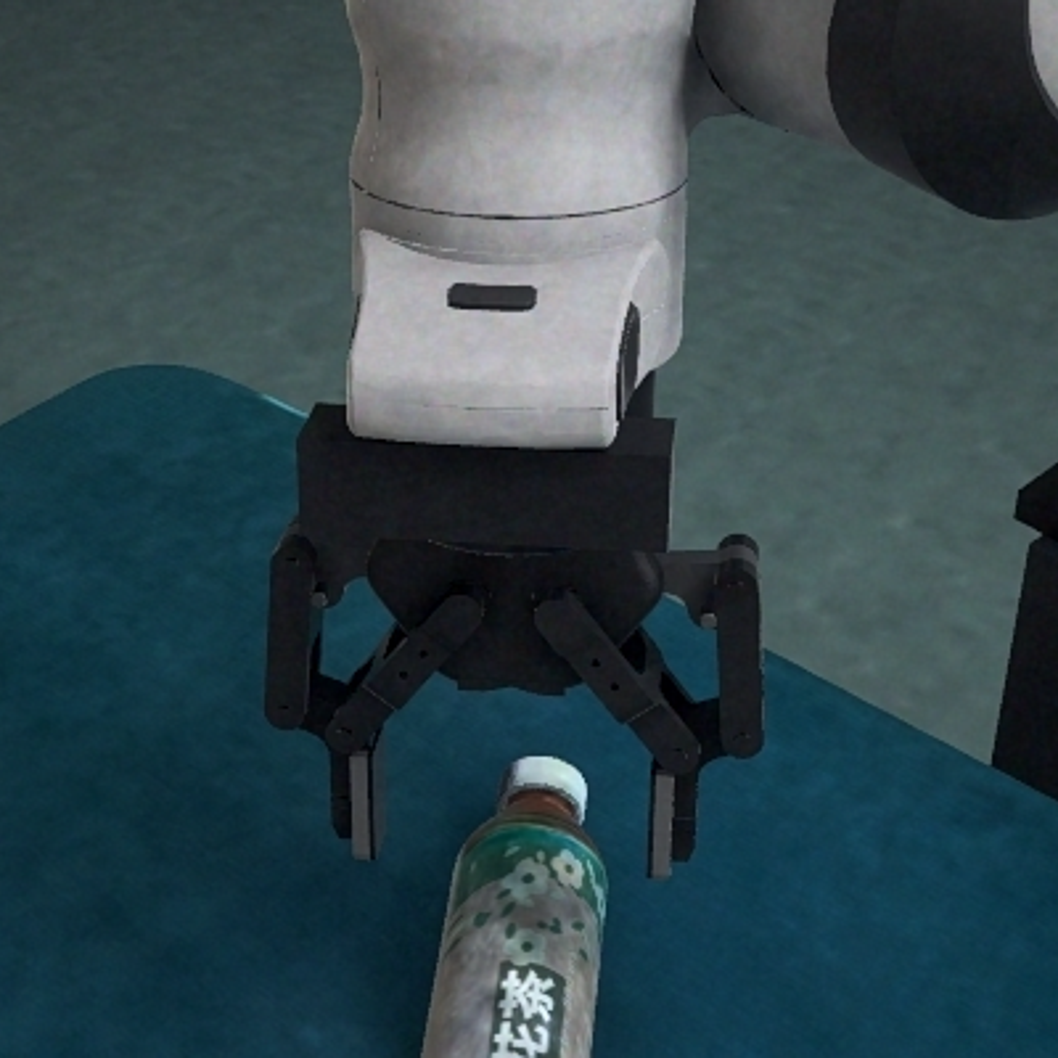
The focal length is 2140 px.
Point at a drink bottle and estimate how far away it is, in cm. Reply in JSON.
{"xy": [522, 956], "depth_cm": 67.5}
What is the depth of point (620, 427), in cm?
52.2
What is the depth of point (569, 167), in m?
0.519
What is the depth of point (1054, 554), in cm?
90.4
